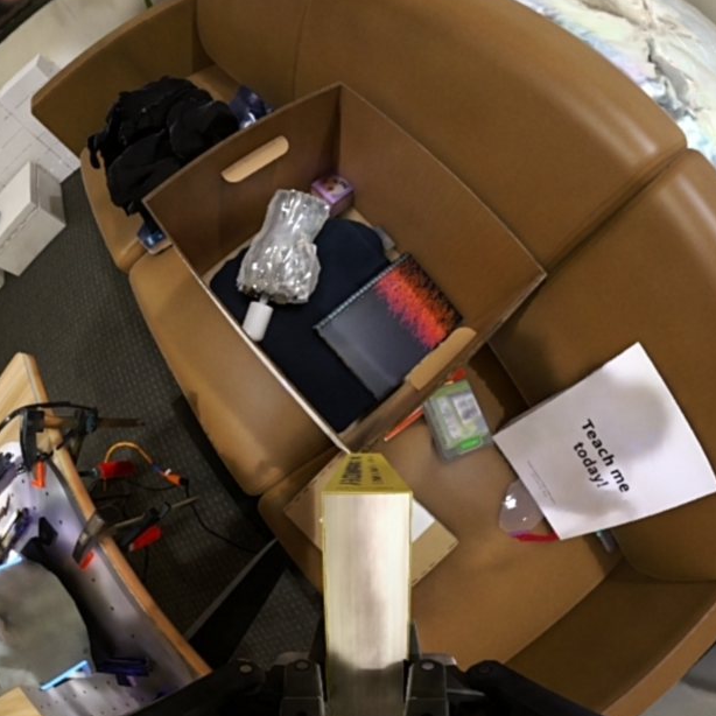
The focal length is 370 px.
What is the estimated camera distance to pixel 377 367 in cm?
57.1

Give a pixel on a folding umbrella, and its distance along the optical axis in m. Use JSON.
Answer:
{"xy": [278, 258], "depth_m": 0.522}

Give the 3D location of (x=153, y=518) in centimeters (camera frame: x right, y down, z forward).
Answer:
(-25.9, 19.7, 38.1)

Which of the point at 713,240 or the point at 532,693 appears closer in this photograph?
the point at 532,693

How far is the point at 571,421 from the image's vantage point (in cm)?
44.1

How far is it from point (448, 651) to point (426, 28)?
94.9 cm

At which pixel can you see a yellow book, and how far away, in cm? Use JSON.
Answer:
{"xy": [362, 645], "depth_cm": 10.0}

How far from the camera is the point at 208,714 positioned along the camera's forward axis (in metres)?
0.063

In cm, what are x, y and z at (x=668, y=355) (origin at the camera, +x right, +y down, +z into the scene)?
(34.5, -0.9, 30.5)

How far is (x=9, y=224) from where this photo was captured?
3.268 ft

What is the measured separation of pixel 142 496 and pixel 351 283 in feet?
3.369

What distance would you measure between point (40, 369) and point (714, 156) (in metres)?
2.236

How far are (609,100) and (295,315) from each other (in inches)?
20.45

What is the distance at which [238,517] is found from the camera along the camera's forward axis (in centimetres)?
101.3

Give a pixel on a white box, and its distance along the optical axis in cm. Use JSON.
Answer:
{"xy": [16, 238], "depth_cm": 107.7}

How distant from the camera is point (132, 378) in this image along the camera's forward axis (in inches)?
43.53

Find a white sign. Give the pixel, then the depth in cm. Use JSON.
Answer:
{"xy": [581, 484], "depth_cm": 45.2}

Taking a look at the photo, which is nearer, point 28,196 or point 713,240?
point 713,240

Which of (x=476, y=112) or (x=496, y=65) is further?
(x=476, y=112)

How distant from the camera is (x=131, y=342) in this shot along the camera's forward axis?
44.42 inches

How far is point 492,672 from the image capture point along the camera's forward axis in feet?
0.267

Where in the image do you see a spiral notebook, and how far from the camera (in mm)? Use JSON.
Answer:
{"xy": [373, 345], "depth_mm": 576}
